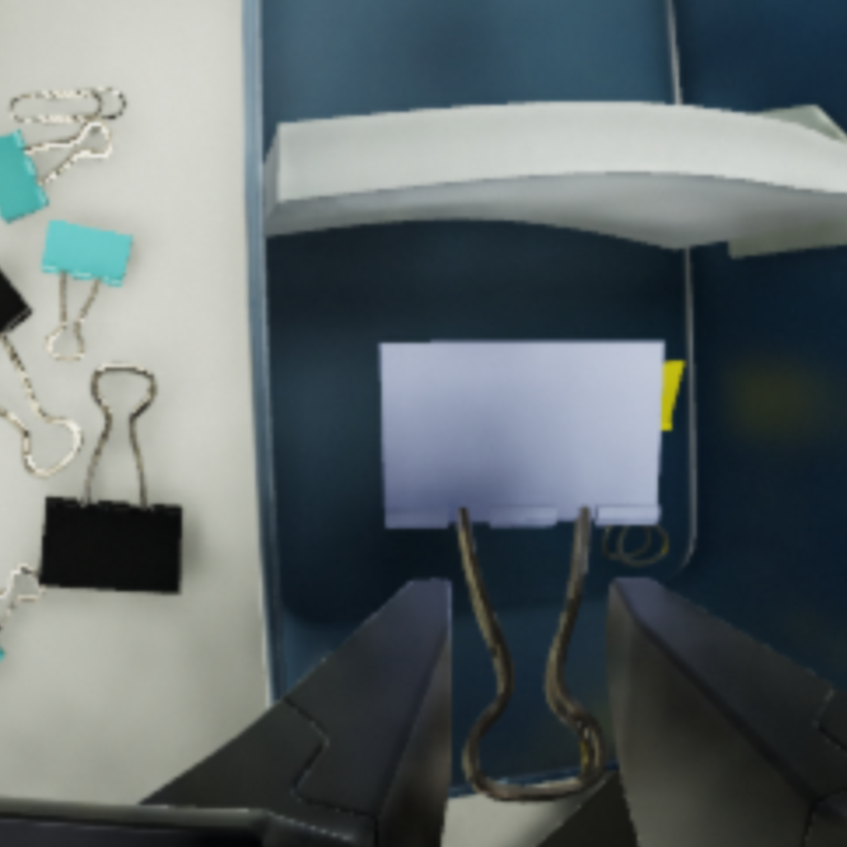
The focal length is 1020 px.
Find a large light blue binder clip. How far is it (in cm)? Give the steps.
Location: (512, 414)
Edge pixels: (523, 343), (523, 805)
Size in the image = 805 - 343 = 462 px
Real size ~ 5.0 cm
Distance = focal length * real size / size in the image = 1020 * 5.0 / 462 = 11.0 cm
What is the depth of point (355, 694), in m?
0.076
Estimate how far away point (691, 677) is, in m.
0.079
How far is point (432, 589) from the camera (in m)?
0.103
